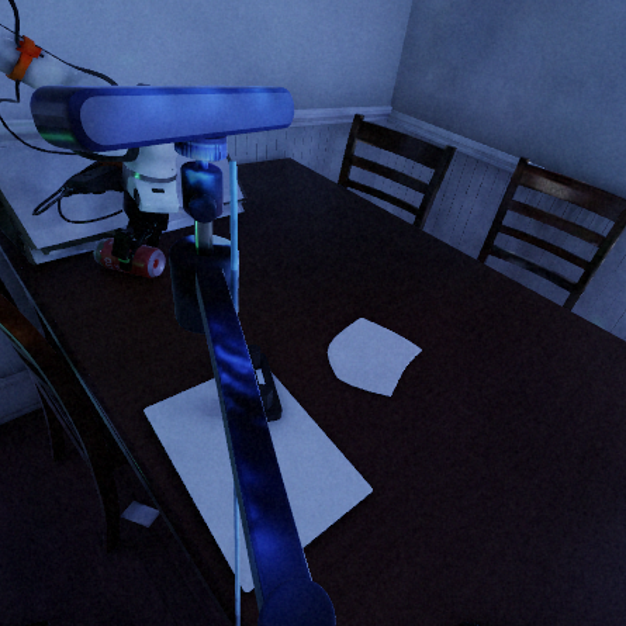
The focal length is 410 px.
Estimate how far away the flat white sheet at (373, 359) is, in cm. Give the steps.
Physical span ≈ 14.8 cm
Endpoints: (335, 337), (400, 375)
Apparent span = sqrt((400 - 335)^2 + (375 - 337)^2) = 75 px
Depth = focal length * physical span / apparent span = 410 * 14.8 / 75 = 80.9 cm
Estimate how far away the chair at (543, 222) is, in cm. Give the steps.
Physical span ≈ 40.4 cm
Endpoints: (500, 201), (607, 254)
Apparent span = sqrt((607 - 500)^2 + (254 - 201)^2) = 119 px
Depth = focal length * physical span / apparent span = 410 * 40.4 / 119 = 139.2 cm
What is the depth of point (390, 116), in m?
1.93
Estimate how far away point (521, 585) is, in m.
0.51
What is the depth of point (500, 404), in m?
0.76
